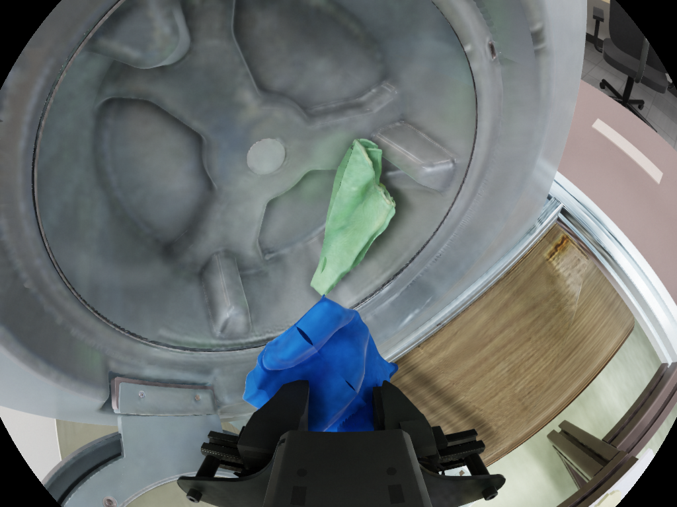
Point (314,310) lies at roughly 9.2 cm from the camera.
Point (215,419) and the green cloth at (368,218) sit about 17.8 cm from each other.
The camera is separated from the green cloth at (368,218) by 17.9 cm.
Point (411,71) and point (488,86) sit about 6.2 cm from each other.
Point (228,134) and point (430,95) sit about 12.9 cm from each other.
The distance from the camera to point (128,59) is 4.5 cm.
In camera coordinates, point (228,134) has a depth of 13.1 cm.
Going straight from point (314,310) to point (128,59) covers 10.9 cm.
